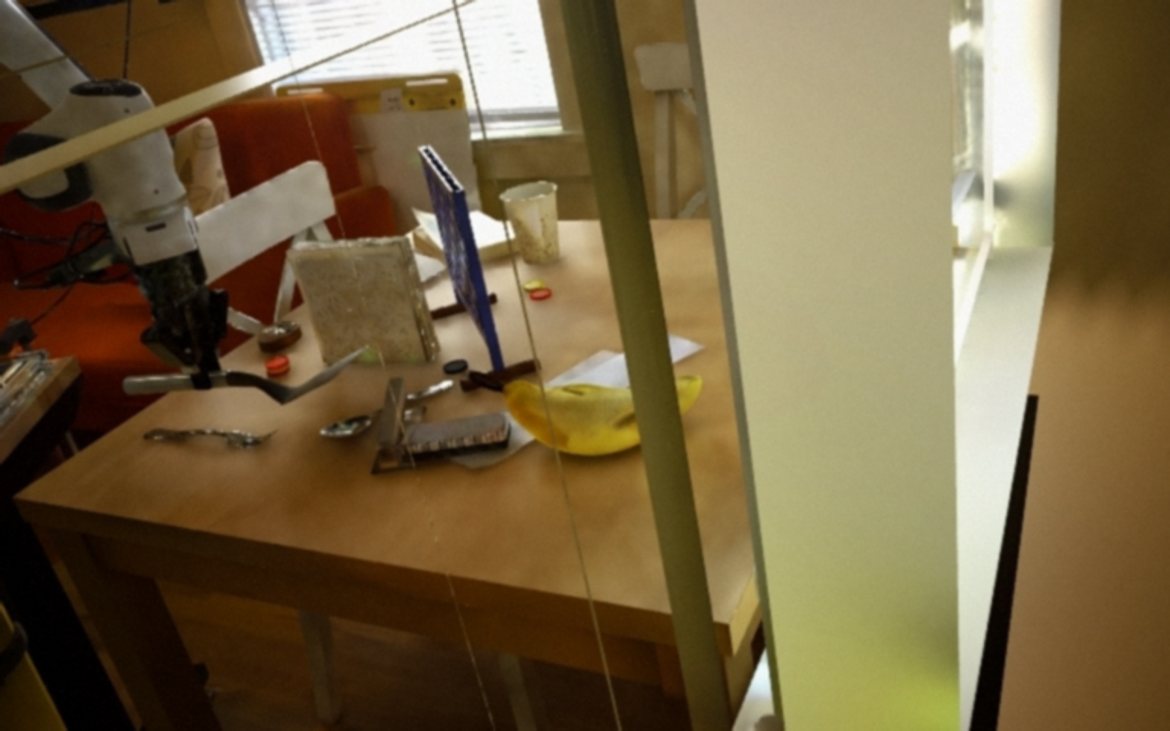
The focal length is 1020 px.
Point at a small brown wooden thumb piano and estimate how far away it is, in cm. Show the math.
Location: (290, 337)
Endpoints: (259, 346), (299, 325)
Size in pixels = sqrt((299 - 259)**2 + (346 - 325)**2) = 45 px
Physical size ~ 6.6 cm
Depth = focal length * physical size / size in pixels = 1020 * 6.6 / 45 = 149.6 cm
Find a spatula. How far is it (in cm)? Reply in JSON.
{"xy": [308, 386], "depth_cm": 115.1}
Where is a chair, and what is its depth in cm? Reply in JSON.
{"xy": [655, 72], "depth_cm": 218.2}
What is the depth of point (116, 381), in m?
2.43
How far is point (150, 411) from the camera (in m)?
1.36
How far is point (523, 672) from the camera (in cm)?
150.4
